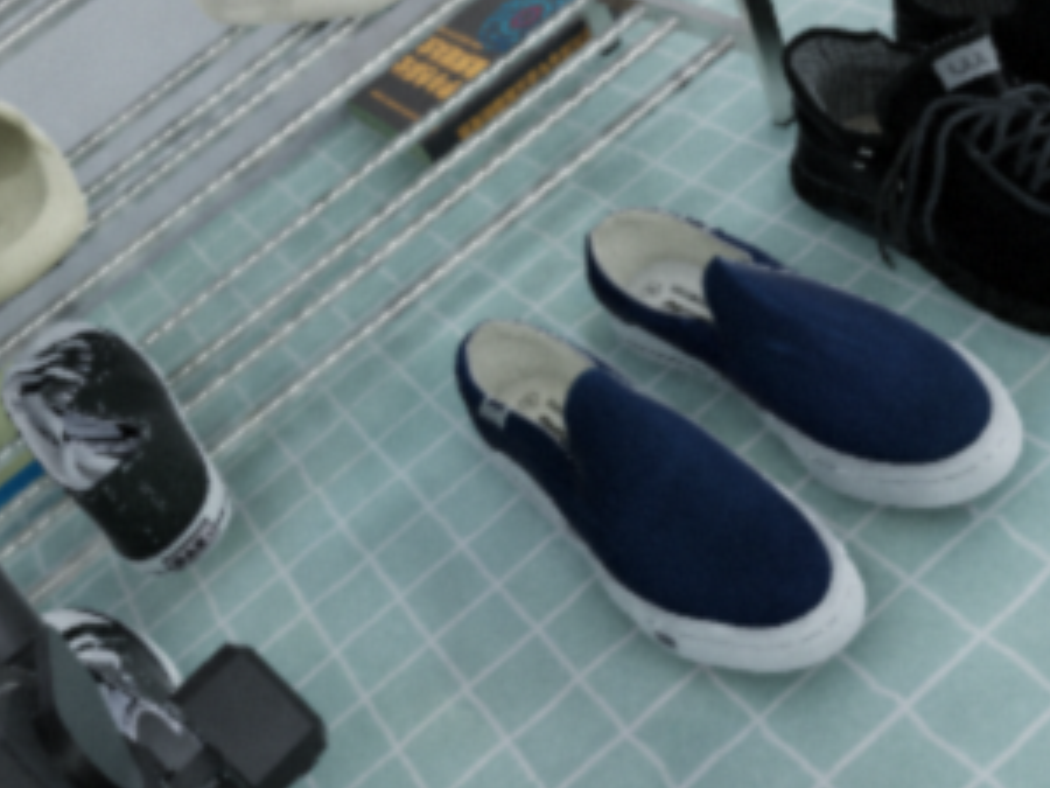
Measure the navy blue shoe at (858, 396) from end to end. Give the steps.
True size ≈ 25.2 cm
Endpoints: (585, 260), (1007, 471)
Size in the image = √((1007 - 585)² + (471 - 260)²) = 472 px
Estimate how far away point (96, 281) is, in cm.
61.7
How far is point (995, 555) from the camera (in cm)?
51.6
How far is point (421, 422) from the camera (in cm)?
74.6
